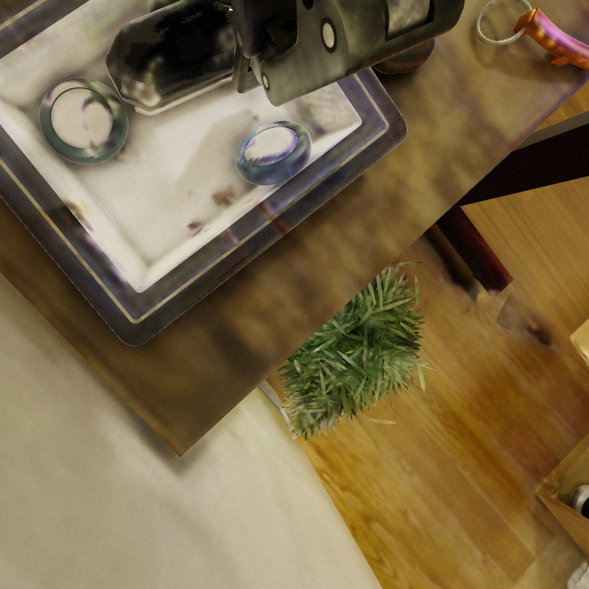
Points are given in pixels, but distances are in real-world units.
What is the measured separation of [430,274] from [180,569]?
1056mm

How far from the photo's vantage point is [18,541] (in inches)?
3.17

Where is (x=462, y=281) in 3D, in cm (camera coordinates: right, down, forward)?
(47.7, -4.5, 111.2)

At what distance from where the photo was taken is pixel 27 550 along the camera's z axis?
3.19 inches

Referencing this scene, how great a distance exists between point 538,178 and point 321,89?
68.7 centimetres

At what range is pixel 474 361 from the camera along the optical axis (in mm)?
1142

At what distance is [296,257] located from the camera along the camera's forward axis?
19.0 centimetres

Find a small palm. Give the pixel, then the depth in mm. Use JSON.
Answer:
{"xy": [333, 343], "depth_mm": 617}

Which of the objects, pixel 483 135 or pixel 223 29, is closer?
pixel 223 29

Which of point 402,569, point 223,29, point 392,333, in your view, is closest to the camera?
point 223,29

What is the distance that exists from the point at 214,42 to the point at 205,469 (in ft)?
0.738

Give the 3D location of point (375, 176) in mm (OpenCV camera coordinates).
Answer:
(42, -65, 199)

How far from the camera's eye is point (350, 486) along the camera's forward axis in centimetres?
106.4

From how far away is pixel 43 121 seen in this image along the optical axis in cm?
14.1

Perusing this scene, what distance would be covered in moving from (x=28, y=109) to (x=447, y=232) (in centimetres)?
101.0

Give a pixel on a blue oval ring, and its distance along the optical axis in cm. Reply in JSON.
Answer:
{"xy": [270, 155], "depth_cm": 15.7}

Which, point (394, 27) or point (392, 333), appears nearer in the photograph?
point (394, 27)

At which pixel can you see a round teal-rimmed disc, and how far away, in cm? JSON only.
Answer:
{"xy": [85, 110], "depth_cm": 14.4}

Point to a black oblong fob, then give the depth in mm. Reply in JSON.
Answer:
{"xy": [155, 70], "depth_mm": 145}

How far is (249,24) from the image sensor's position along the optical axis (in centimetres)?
10.4

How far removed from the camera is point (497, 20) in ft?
0.695
